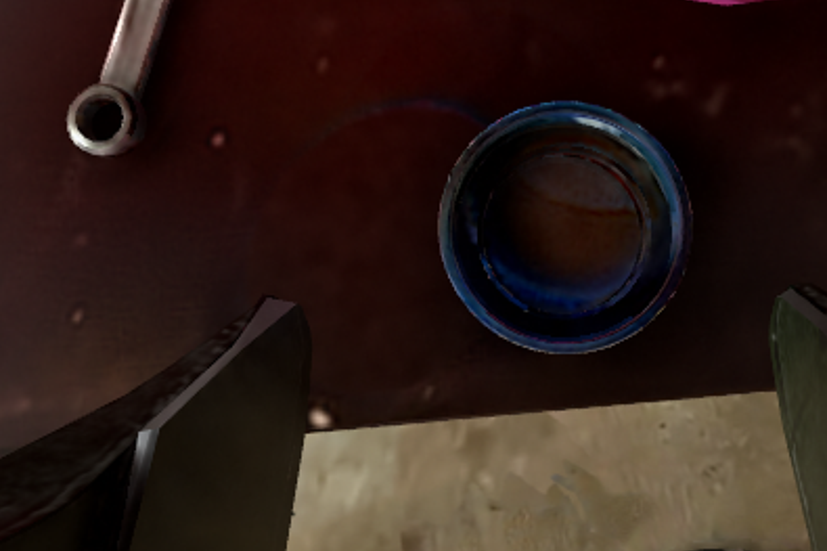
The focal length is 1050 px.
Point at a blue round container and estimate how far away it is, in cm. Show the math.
Pixel: (570, 260)
Endpoints: (476, 138), (655, 317)
Size in pixels = sqrt((655 - 476)**2 + (317 - 138)**2) = 253 px
Real size ~ 4.2 cm
Depth = focal length * real size / size in pixels = 1050 * 4.2 / 253 = 17.4 cm
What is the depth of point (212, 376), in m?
0.108
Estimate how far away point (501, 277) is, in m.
0.187
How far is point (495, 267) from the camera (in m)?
0.187
